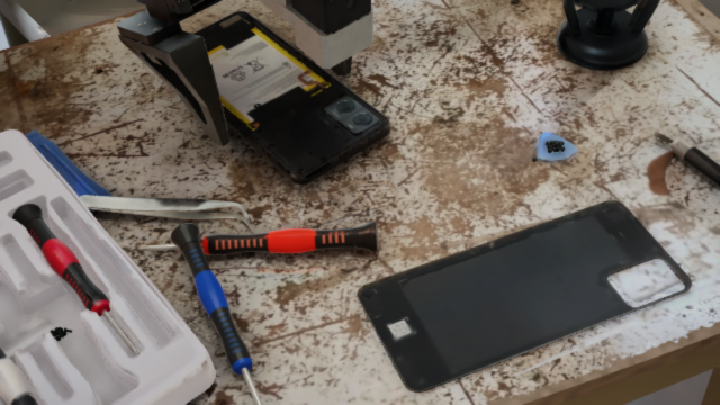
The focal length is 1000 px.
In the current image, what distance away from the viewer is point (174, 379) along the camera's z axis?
45.1 centimetres

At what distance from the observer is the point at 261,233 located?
0.525 metres

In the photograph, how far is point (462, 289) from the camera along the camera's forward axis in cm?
50.1

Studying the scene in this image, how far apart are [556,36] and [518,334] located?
0.795 feet

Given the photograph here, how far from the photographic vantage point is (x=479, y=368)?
1.528ft

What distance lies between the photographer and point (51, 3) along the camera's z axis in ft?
3.878

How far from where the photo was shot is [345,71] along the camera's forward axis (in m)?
0.609

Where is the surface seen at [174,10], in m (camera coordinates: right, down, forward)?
(-0.096, -0.099, 0.518)

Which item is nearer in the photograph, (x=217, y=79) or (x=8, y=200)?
(x=8, y=200)

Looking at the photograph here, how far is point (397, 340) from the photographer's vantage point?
480mm

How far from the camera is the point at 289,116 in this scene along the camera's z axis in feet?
1.948

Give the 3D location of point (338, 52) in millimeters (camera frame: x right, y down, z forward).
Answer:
(-11, -73, 489)

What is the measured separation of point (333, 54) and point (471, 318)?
0.477 feet

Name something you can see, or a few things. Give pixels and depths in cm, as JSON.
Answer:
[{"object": "black phone back cover", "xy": [475, 299], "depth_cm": 49.6}, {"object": "red black screwdriver", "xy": [66, 261], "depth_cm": 50.6}, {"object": "steel curved tweezers", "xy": [99, 203], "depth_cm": 55.2}]

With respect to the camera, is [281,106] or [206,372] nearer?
[206,372]

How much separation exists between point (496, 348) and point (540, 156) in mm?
139

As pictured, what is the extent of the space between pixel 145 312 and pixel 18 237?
0.270 ft

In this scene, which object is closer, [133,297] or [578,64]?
[133,297]
